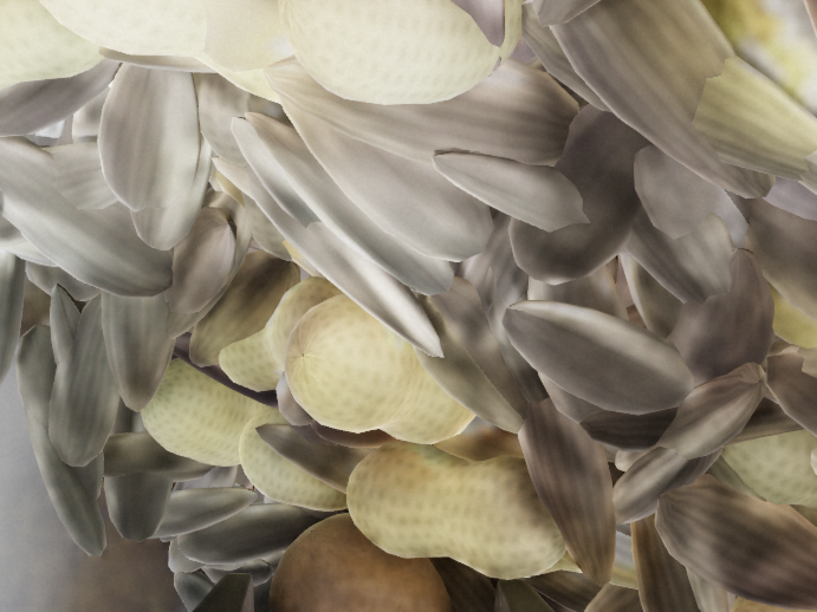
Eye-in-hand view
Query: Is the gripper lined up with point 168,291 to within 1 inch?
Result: No
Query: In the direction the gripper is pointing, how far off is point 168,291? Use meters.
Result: About 0.007 meters
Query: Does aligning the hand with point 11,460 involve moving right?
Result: No
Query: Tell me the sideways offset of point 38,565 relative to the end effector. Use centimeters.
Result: Left: 4.0 centimeters
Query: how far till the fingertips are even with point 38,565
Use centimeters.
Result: About 0.8 centimeters
